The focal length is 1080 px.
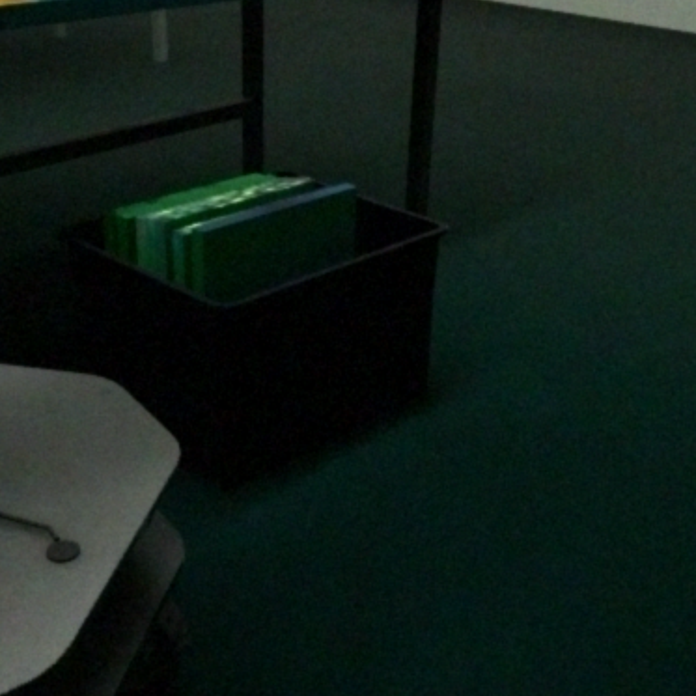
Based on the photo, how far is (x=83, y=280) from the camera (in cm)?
175.0

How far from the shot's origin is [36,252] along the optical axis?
2511mm

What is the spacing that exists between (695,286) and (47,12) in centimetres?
160.7

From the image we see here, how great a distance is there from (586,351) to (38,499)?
4.563 ft

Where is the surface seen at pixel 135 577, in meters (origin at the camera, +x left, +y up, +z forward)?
(0.212, -0.229, 1.082)

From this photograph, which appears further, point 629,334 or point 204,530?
point 629,334

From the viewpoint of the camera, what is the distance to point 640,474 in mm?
1746

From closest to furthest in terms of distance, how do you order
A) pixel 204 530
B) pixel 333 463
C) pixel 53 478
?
pixel 53 478, pixel 204 530, pixel 333 463

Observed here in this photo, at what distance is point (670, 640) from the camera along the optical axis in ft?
4.564

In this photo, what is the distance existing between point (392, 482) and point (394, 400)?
0.786 ft

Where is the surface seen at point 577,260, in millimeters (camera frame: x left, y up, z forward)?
(-557, 213, 2597)

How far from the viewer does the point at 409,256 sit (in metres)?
1.790

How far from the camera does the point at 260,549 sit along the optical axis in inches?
60.57

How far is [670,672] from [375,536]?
45.3cm

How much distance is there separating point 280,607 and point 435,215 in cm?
161.4

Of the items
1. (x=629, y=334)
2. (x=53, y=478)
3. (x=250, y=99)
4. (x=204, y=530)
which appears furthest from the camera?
(x=250, y=99)

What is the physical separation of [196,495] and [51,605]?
79.2 centimetres

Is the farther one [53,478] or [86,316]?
[86,316]

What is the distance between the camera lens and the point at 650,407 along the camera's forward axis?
195.0 cm

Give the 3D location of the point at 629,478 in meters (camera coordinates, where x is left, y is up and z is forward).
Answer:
(-0.458, -0.212, 1.735)

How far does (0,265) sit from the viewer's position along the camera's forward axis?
2.434m

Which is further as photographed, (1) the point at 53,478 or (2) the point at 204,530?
(2) the point at 204,530

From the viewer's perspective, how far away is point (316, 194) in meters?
1.740
